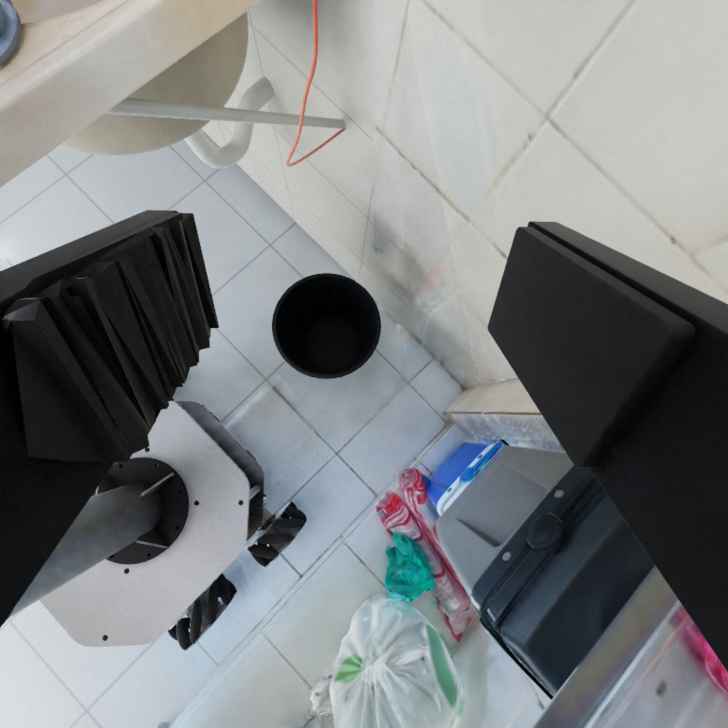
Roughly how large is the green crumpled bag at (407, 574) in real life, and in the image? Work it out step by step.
Actual size ≈ 12.8 cm
Edges: (385, 573), (428, 576)
Size in the image = √((428 - 385)² + (576 - 573)²) = 43 px
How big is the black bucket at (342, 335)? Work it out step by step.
Actual size ≈ 31.0 cm
Edges: (288, 363), (364, 288)
Size in the image = √((364 - 288)² + (363 - 288)²) = 107 px
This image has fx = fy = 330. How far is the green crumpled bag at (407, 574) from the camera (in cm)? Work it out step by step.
Depth = focal length × actual size / size in the image = 330 × 12.8 / 43 = 98.2 cm
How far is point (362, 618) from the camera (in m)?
0.951
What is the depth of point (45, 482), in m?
0.041
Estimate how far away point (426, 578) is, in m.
0.988
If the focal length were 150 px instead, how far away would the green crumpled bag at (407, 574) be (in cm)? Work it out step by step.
Depth = focal length × actual size / size in the image = 150 × 12.8 / 43 = 44.7 cm
